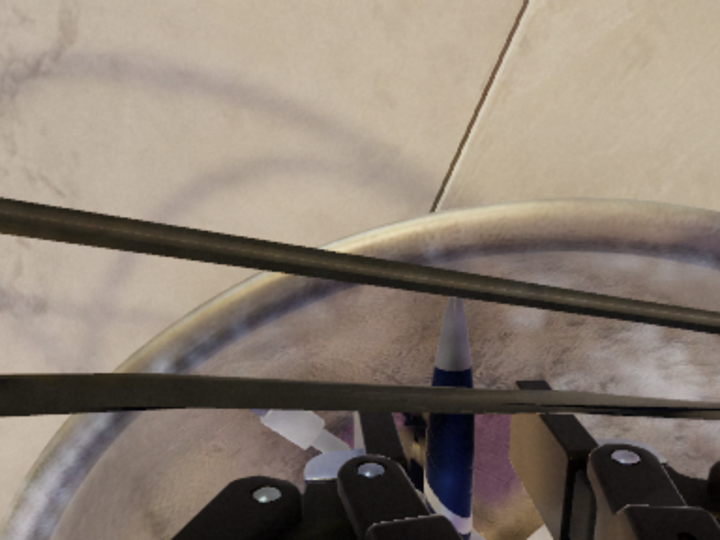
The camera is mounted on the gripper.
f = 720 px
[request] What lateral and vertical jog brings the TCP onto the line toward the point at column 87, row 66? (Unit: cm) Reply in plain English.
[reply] Relative to where the gripper currently aims, the point at column 87, row 66 lies 8.2 cm to the left and 7.8 cm up.
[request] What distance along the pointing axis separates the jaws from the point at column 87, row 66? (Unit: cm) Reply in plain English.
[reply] The remaining forward travel before the fingers are even with the point at column 87, row 66 is 2.1 cm.
